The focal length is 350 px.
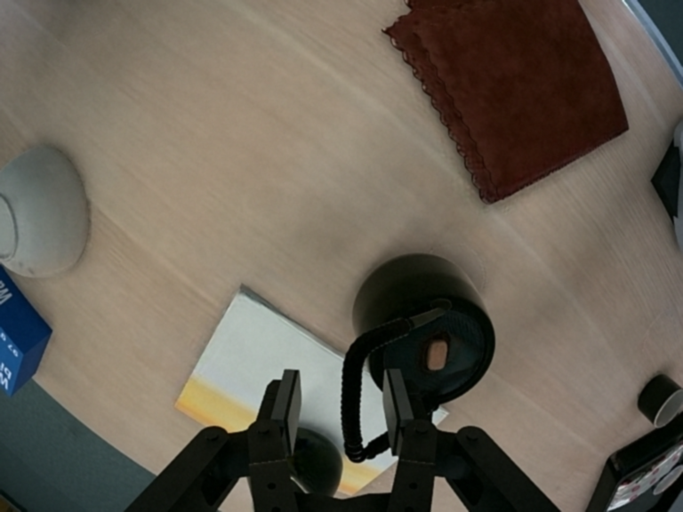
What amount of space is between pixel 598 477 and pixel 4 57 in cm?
89.2

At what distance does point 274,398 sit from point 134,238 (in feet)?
0.601

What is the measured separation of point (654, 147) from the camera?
0.220 m

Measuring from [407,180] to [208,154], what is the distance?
139 mm

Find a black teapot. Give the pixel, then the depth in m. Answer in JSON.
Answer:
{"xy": [377, 307], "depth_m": 0.202}

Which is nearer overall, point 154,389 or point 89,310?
point 89,310

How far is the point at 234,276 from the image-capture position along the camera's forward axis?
25.1 centimetres

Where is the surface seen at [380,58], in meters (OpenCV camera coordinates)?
(0.026, -0.132, 0.208)

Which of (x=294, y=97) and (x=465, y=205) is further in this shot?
(x=465, y=205)

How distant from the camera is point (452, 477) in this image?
11.0 centimetres

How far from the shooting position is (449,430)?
0.298 metres

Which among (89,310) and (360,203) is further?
(89,310)

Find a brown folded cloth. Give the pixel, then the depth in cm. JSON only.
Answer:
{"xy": [475, 59], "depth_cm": 20.1}

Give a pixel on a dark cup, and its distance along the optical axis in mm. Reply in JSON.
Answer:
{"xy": [662, 397], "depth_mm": 262}

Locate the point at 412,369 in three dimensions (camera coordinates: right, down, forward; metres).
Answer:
(0.042, 0.067, 0.198)

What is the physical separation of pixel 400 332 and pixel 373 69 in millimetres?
168

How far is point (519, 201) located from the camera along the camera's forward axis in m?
0.236

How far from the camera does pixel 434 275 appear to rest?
0.664ft

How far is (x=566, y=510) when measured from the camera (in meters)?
0.370

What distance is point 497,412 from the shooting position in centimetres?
29.4
